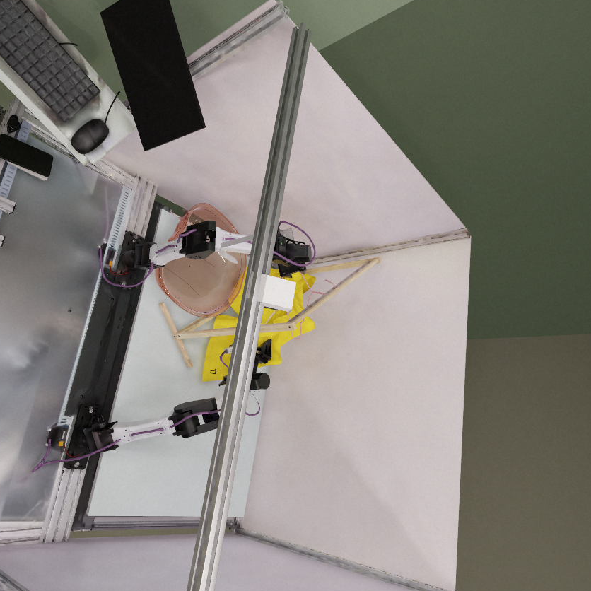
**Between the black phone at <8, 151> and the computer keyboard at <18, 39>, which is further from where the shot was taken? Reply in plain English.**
The black phone is farther.

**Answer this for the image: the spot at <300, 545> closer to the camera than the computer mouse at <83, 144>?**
Nope.

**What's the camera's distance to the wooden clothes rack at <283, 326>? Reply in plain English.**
Roughly 1.48 meters from the viewpoint.

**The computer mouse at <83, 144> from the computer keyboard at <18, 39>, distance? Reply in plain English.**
Roughly 0.26 meters in a straight line.

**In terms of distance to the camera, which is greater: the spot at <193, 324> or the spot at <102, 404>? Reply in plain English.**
Farther: the spot at <193, 324>

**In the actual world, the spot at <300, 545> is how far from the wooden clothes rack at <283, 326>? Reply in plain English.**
They're about 0.91 meters apart.

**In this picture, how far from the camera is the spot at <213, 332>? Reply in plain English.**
1.69 meters or so.

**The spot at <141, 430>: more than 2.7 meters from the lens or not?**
Nope.

